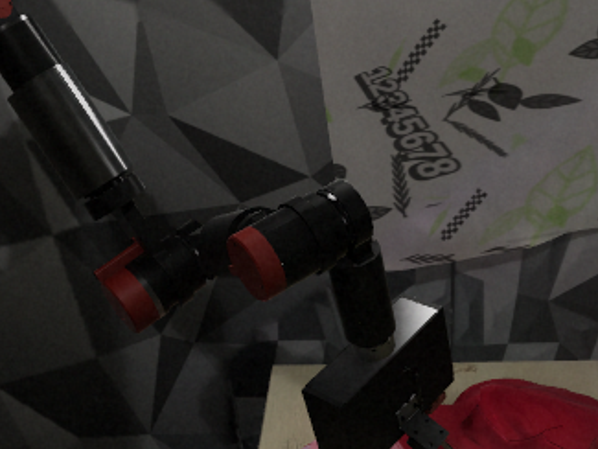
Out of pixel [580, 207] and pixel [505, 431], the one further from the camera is pixel [580, 207].
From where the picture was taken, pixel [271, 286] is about 64.7 cm away.
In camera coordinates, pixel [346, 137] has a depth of 113.8 cm.
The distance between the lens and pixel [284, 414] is 106.6 cm.
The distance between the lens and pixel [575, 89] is 107.7 cm.
